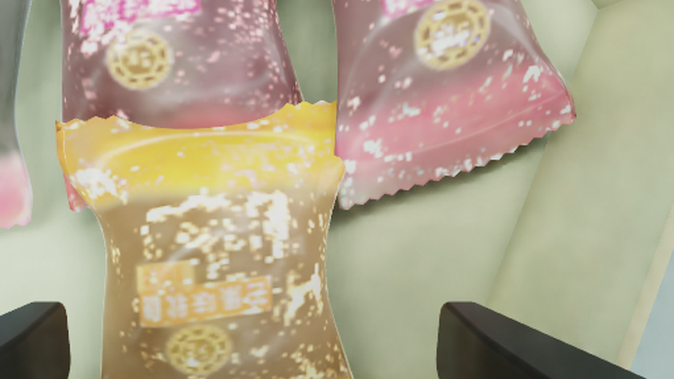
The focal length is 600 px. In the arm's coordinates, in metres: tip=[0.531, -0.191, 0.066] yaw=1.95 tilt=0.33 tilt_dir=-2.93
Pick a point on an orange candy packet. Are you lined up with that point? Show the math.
Orange candy packet: pixel (256, 217)
Where the gripper would land: (247, 311)
Error right in the picture ≈ 0.002 m
Error up in the picture ≈ 0.016 m
Picture right, in the arm's axes = (cos(yaw), sin(yaw)) = (cos(1.95), sin(1.95)) = (-0.370, 0.929)
Picture up, in the arm's axes = (-sin(yaw), cos(yaw)) = (-0.929, -0.370)
Move = error right × picture right + error up × picture up = 0.002 × (-0.370, 0.929) + 0.016 × (-0.929, -0.370) = (-0.016, -0.004) m
Target = tip + move = (0.531, -0.191) + (-0.016, -0.004) = (0.515, -0.195) m
Distance to move = √((-0.016)² + (-0.004)²) = 0.016 m
Lined up (within 0.02 m)? 0.016 < 0.02, so yes
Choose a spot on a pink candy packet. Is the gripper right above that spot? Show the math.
Pink candy packet: pixel (455, 56)
Where the gripper would land: (247, 311)
Error right in the picture ≈ 0.039 m
Error up in the picture ≈ 0.046 m
Picture right, in the arm's axes = (cos(yaw), sin(yaw)) = (cos(1.95), sin(1.95)) = (-0.370, 0.929)
Picture up, in the arm's axes = (-sin(yaw), cos(yaw)) = (-0.929, -0.370)
Move = error right × picture right + error up × picture up = 0.039 × (-0.370, 0.929) + 0.046 × (-0.929, -0.370) = (-0.057, 0.019) m
Target = tip + move = (0.531, -0.191) + (-0.057, 0.019) = (0.474, -0.172) m
Distance to move = √((-0.057)² + 0.019²) = 0.060 m
Lined up (within 0.02 m)? 0.060 ≥ 0.02, so no
